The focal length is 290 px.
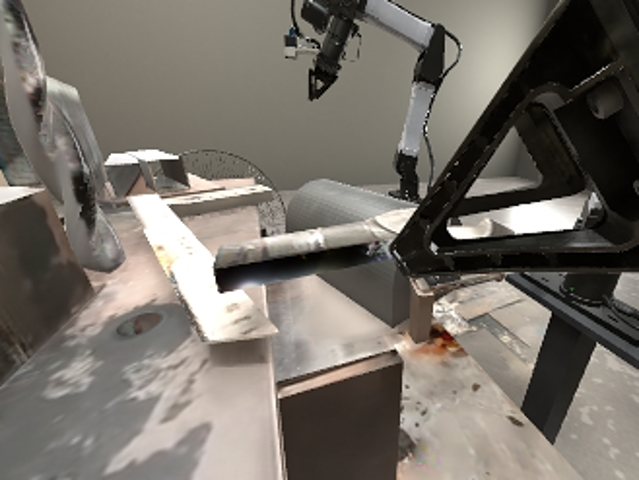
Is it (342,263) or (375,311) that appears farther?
(375,311)

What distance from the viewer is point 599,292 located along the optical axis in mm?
319

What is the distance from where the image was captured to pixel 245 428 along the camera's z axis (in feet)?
0.35

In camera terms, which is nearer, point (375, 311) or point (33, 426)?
point (33, 426)

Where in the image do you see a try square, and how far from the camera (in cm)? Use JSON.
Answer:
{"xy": [181, 267], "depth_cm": 18.7}

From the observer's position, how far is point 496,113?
0.07m

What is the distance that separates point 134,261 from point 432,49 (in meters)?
0.83

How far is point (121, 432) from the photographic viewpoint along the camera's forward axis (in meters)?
0.12

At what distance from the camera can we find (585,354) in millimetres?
358

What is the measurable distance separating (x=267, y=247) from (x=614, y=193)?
10.7 cm

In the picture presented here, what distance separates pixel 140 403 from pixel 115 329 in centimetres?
6.1

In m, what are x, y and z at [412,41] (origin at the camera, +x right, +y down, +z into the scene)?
(0.267, -0.519, 0.756)

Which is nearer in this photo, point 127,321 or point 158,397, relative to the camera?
point 158,397

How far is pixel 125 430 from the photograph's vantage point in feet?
0.38

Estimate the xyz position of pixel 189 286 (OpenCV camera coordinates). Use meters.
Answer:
(-0.060, 0.025, 0.165)

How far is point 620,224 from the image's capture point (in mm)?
54

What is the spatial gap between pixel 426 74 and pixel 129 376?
0.88 metres

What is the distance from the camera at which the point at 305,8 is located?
2.496 feet
